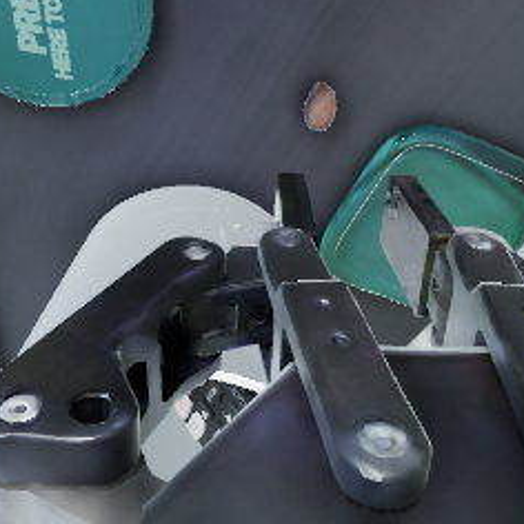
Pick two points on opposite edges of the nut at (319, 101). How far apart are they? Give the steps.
Real span ≈ 2.1 cm
Endpoints: (319, 79), (319, 131)
Span in pixels = 131 - 79 = 52 px
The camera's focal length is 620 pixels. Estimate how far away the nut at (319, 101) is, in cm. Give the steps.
Distance = focal length × real span / span in pixels = 620 × 2.1 / 52 = 25.0 cm
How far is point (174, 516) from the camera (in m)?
0.071
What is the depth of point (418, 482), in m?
0.070
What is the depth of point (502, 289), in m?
0.103
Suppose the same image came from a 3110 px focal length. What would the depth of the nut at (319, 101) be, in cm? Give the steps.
Distance = focal length × real span / span in pixels = 3110 × 2.1 / 52 = 125.6 cm
